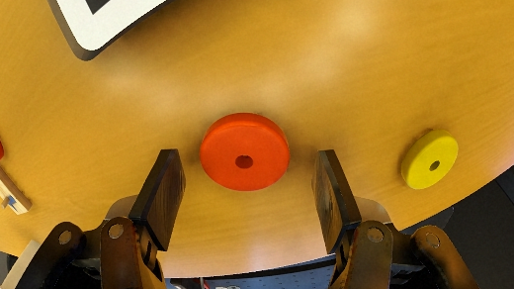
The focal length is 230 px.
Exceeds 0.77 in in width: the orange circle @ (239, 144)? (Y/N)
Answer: Y
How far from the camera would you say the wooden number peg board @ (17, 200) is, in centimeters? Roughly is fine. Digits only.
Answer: 13
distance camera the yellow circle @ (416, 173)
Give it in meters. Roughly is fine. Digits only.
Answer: 0.10
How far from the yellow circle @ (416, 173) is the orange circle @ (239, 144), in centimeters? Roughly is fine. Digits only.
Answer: 9
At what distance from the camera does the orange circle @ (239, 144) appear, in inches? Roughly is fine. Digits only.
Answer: 3
